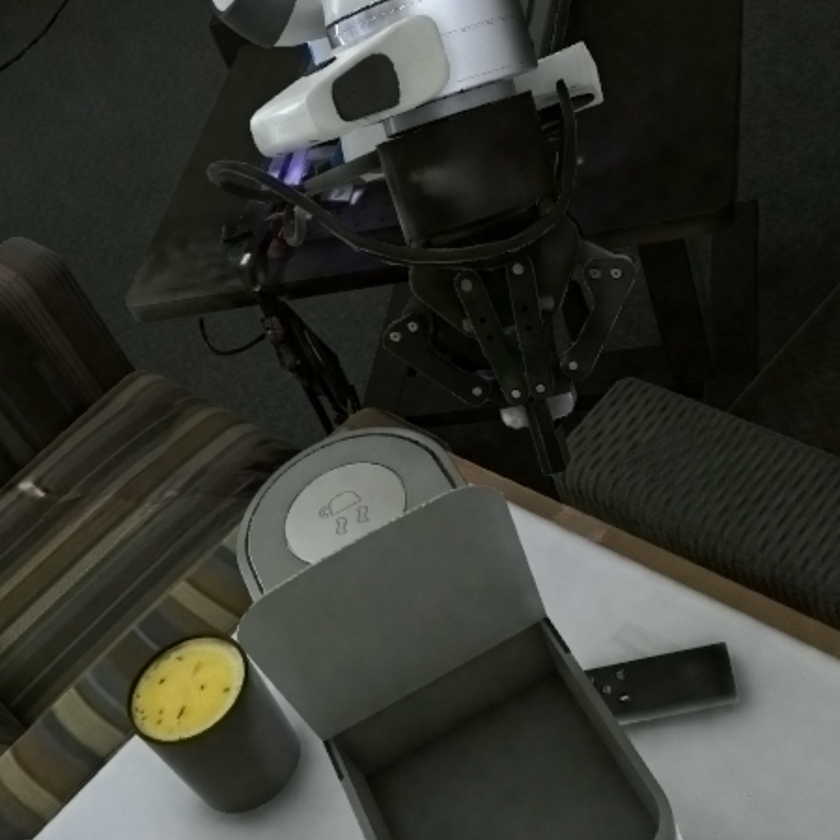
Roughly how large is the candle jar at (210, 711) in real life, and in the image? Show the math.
Real size ≈ 12.9 cm
Opposite edges: (153, 654), (285, 786)
Size in pixels = √((285 − 153)² + (786 − 654)²) = 187 px
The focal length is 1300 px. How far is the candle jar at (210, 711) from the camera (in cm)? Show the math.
Depth = focal length × real size / size in pixels = 1300 × 12.9 / 187 = 89.7 cm
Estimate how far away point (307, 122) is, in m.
0.534
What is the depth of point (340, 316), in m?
2.388
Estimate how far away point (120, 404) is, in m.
1.696
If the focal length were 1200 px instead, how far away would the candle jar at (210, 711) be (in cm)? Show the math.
Depth = focal length × real size / size in pixels = 1200 × 12.9 / 187 = 82.8 cm
